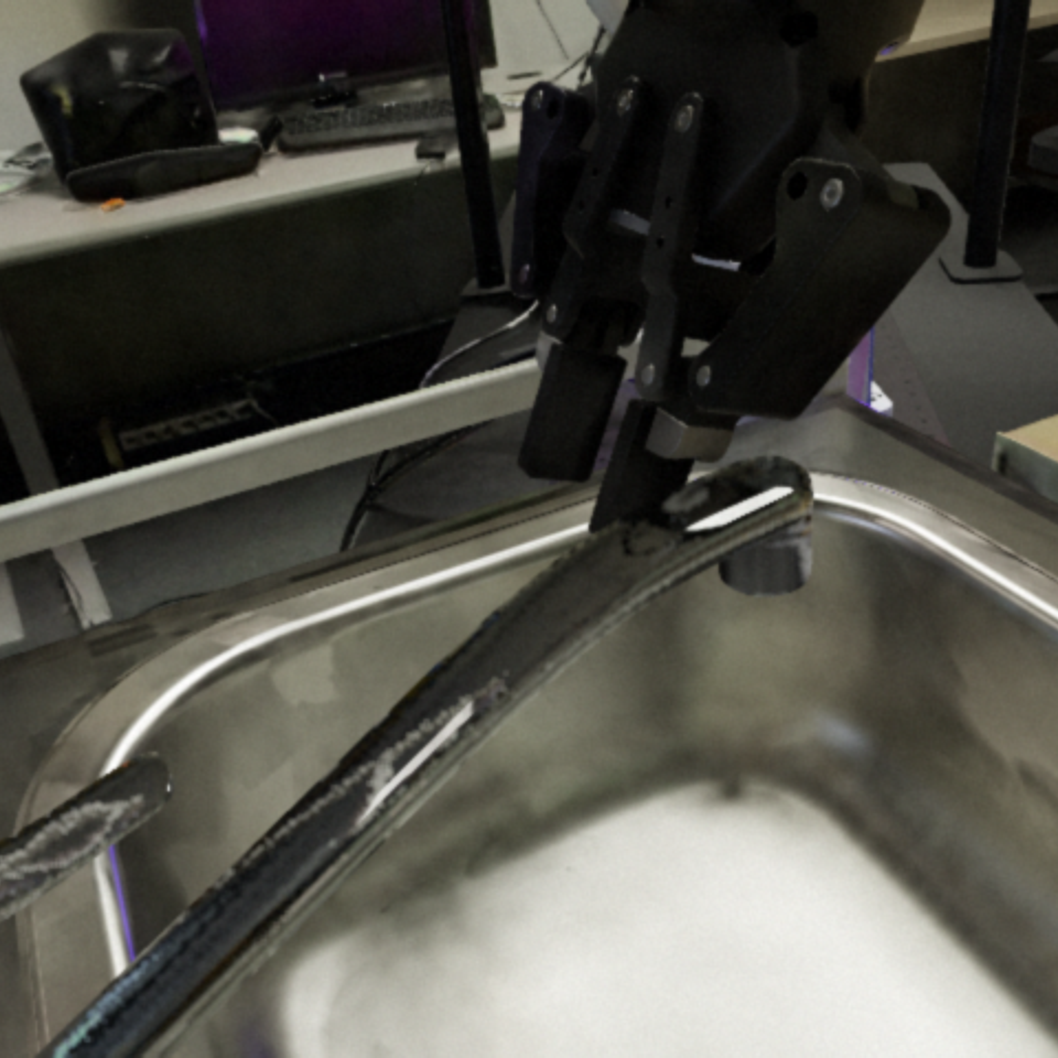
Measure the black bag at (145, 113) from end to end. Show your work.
True span ≈ 31.3 cm
Opposite edges: (51, 152), (204, 90)
Span in the image = √((204 − 51)² + (152 − 90)²) = 165 px
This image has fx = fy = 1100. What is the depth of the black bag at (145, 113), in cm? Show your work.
Distance = focal length × true span ÷ span in the image = 1100 × 31.3 ÷ 165 = 208.7 cm
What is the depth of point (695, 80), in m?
0.25
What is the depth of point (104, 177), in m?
1.94
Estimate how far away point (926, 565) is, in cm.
47.1
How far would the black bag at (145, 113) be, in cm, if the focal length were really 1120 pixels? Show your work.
Distance = focal length × true span ÷ span in the image = 1120 × 31.3 ÷ 165 = 212.5 cm
